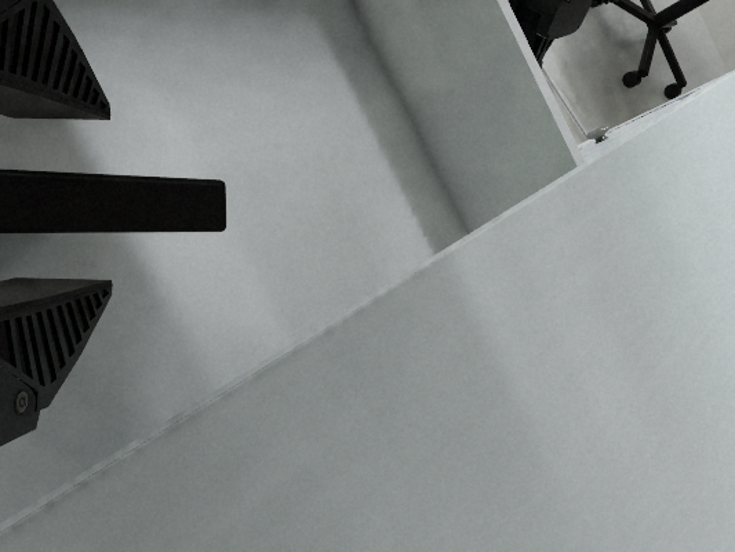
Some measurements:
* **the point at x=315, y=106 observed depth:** 47 cm
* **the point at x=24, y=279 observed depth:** 20 cm
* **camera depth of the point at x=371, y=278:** 46 cm
